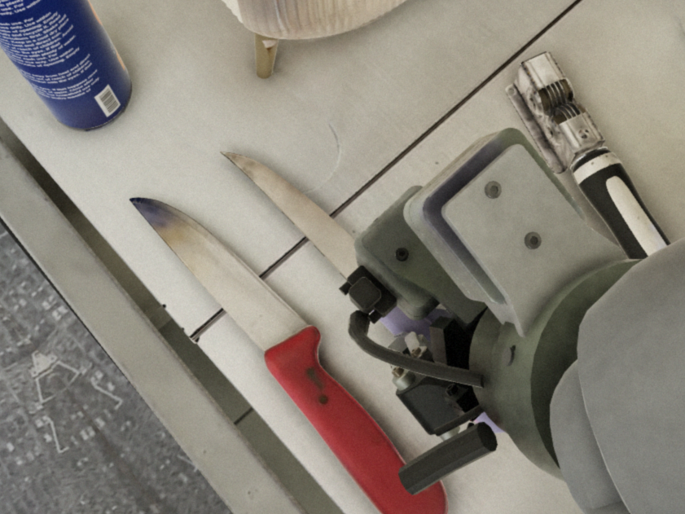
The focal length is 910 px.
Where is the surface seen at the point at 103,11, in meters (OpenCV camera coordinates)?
(-0.163, -0.168, 0.613)

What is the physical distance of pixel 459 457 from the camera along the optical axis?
32.7cm

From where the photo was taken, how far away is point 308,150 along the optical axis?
578 mm

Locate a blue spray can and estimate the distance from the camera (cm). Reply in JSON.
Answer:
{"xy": [49, 57], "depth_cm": 49.8}

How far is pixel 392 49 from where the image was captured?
59.8cm

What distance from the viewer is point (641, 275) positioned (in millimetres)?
230

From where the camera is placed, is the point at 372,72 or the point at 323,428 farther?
the point at 372,72

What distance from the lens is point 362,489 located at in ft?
1.640

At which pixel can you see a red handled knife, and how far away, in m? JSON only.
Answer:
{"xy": [299, 339], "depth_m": 0.527}

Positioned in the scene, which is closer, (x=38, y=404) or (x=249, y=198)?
(x=249, y=198)

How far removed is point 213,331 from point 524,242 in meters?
0.300

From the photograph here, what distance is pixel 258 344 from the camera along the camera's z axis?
0.534 m

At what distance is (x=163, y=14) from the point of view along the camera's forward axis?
0.611 metres

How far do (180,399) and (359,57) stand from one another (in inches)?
9.75

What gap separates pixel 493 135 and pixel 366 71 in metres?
0.319

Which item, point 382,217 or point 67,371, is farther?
point 67,371

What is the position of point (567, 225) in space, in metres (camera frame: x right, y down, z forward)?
(0.068, -0.010, 0.285)

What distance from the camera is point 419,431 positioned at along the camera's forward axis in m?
0.525

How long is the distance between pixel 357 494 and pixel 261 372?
0.292 ft

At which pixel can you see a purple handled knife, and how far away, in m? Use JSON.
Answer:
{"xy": [284, 196], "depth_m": 0.556}
